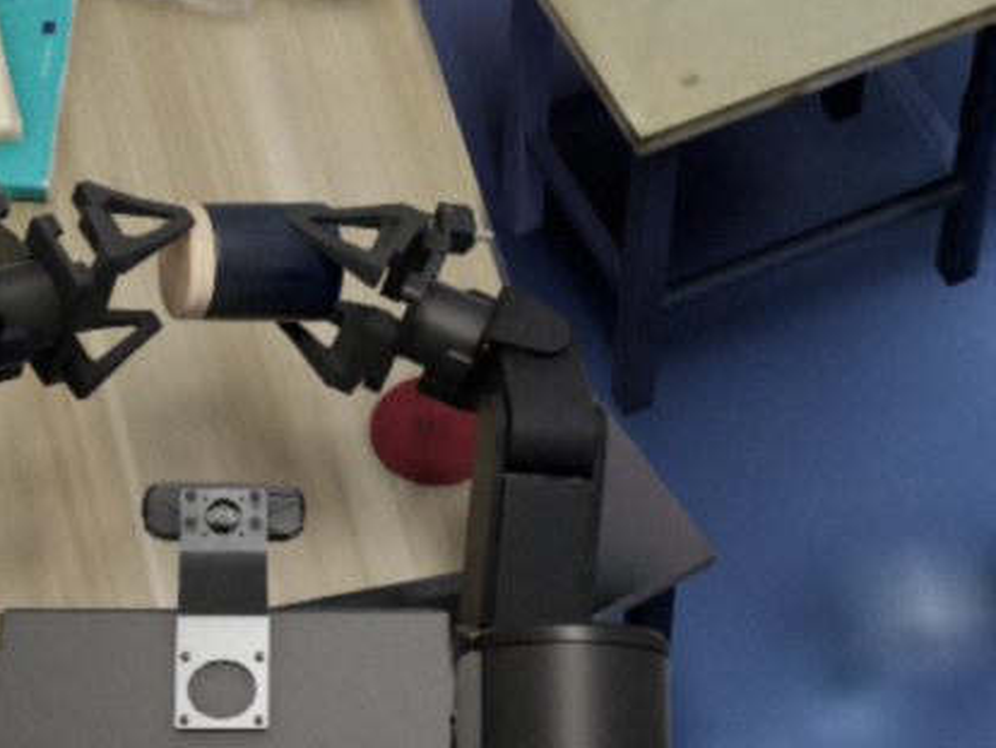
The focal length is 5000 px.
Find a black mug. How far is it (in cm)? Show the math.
Pixel: (205, 282)
Edge pixels: (250, 202), (250, 322)
Size in pixels = 322 - 202 = 120 px
Real size ≈ 7.8 cm
Depth = focal length × real size / size in pixels = 5000 × 7.8 / 120 = 325.0 cm
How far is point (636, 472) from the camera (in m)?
3.845
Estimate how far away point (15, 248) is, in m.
3.224
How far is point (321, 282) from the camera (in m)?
3.261
